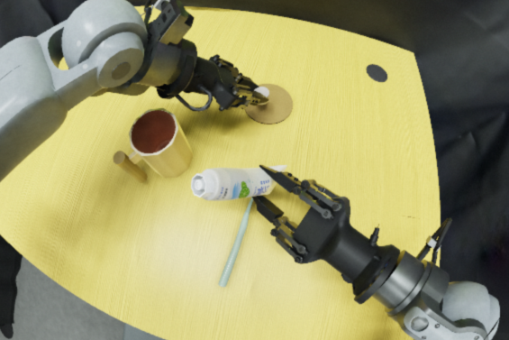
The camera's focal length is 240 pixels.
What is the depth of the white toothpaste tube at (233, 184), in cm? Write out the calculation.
Real size ≈ 3.4 cm
Endpoints: (233, 167), (233, 199)
Size in pixels = 199 - 167 = 32 px
Distance = focal length · real size / size in pixels = 240 · 3.4 / 32 = 25.5 cm
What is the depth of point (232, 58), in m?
0.540
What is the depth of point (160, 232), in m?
0.359
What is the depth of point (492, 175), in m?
0.583
